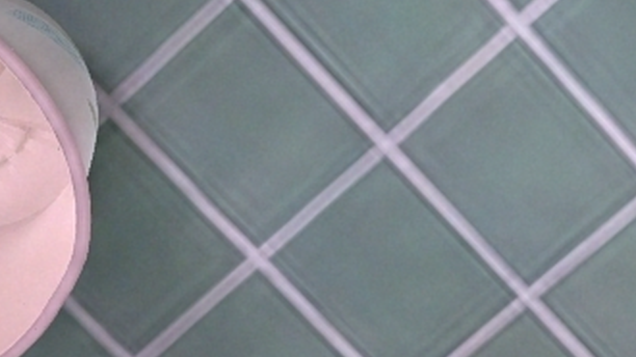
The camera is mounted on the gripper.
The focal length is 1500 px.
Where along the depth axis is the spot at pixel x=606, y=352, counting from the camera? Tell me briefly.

Around 34.2 cm.

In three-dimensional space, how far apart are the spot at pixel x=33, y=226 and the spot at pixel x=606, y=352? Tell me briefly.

About 13.2 cm.

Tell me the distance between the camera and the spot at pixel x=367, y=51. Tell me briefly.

I'd say 32.6 cm.

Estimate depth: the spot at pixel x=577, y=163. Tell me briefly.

Around 33.1 cm.

